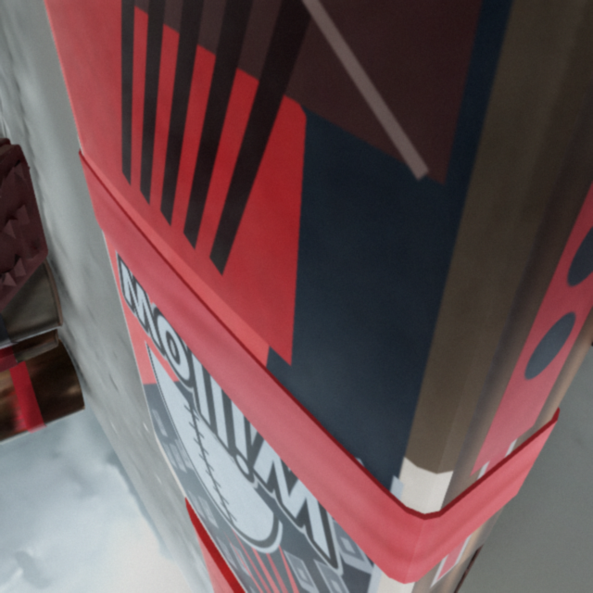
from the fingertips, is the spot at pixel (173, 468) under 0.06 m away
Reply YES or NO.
NO

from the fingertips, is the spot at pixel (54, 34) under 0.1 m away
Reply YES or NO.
YES

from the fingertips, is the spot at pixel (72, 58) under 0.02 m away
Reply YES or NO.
NO

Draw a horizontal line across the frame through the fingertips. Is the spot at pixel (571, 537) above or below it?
below

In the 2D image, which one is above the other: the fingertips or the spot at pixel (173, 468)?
the fingertips

